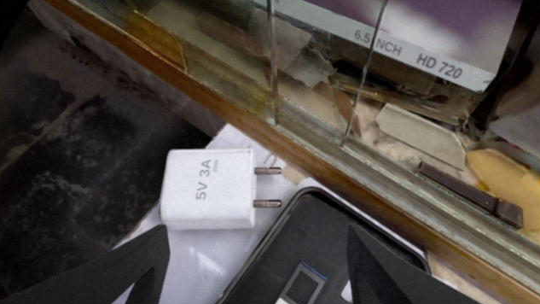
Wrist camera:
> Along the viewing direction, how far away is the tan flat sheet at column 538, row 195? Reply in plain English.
The tan flat sheet lies at roughly 18.1 centimeters from the camera.
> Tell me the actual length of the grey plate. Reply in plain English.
A ruler laid along the grey plate would read about 5.2 centimeters.
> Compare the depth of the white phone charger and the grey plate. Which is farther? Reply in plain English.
Between the white phone charger and the grey plate, the one lying at greater depth is the grey plate.
